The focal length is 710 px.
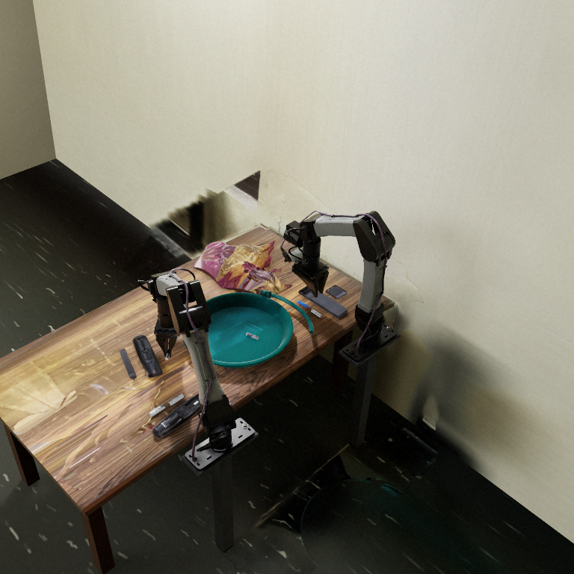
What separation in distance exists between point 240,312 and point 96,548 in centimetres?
85.7

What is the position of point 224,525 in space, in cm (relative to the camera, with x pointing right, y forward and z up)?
(-19.1, 217.8, -73.2)

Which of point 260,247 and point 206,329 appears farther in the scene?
point 260,247

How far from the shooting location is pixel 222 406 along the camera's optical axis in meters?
1.889

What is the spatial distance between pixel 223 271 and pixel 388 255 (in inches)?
27.76

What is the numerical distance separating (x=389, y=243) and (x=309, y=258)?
316 millimetres

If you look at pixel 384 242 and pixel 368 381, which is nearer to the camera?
pixel 384 242

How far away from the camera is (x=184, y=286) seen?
190.9cm

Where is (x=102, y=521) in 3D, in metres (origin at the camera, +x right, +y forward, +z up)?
(-0.535, 2.066, -0.681)

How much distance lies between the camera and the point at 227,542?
2.250 meters

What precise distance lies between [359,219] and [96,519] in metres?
1.148

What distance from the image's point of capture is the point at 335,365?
9.046ft

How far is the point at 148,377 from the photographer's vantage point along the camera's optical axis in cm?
217.6

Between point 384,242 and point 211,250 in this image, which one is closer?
point 384,242

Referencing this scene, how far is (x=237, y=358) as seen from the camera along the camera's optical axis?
2.242m

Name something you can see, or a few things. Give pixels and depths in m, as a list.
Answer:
- dark grey remote (321,298): 2.478 m
- green basin (247,352): 2.263 m
- patterned cloth (224,270): 2.563 m

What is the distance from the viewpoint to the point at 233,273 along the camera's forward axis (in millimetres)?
2548

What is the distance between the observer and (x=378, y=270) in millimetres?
2102
